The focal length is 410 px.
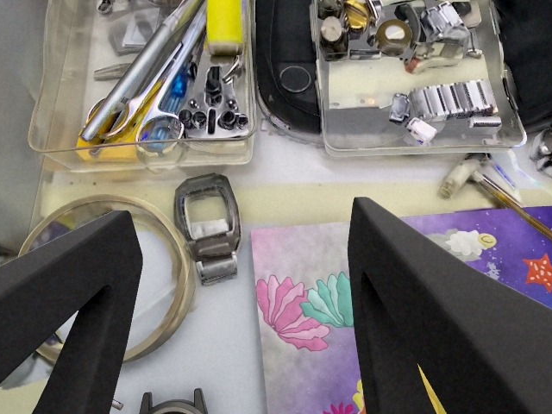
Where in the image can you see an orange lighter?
[545,148]

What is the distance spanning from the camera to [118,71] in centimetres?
25.7

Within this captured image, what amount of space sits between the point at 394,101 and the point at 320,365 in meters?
0.15

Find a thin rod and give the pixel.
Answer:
[507,203]

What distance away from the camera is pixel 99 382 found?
0.07 meters

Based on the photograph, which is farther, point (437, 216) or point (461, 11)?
point (461, 11)

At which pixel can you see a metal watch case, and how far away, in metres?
[226,247], 0.218 metres

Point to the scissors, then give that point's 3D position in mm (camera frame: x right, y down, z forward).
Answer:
[185,49], at (-56, -97, 252)

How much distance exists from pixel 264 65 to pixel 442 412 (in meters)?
0.21

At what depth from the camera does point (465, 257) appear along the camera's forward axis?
21.5cm

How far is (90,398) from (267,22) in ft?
0.80

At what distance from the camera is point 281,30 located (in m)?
0.26

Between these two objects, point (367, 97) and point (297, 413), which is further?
point (367, 97)

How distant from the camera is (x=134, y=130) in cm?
23.9

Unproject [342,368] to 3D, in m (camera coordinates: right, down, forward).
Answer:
(0.033, 0.079, 0.199)

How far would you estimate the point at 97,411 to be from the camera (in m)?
0.07

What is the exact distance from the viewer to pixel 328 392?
19.5cm

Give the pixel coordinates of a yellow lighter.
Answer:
(221, 16)

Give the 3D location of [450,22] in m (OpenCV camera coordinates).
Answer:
(0.105, -0.111, 0.242)

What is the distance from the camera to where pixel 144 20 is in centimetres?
26.7

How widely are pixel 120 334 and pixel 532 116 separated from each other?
241 mm

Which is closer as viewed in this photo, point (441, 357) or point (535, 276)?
point (441, 357)
